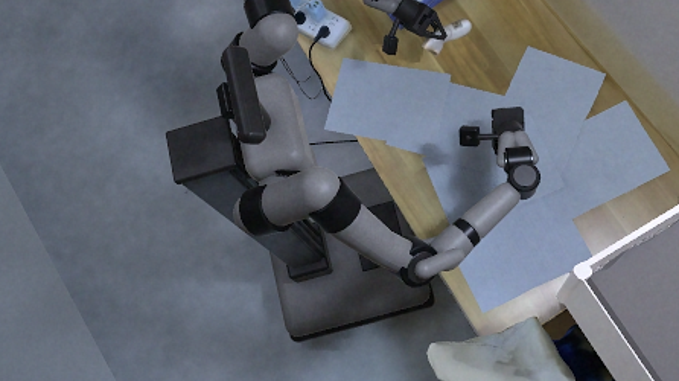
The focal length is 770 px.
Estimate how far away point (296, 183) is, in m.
1.335
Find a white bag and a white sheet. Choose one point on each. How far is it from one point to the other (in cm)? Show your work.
White bag: pixel (509, 358), depth: about 163.4 cm
White sheet: pixel (360, 99), depth: about 202.4 cm
Difference in the image plane: about 68.6 cm
Depth difference = 202.4 - 163.4 = 39.0 cm
Total distance = sqrt(difference in the image plane^2 + depth difference^2) = sqrt(68.6^2 + 39.0^2) = 78.9 cm
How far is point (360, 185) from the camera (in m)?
2.490
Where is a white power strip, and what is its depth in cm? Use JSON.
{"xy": [309, 26], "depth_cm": 206.8}
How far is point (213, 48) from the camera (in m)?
2.937
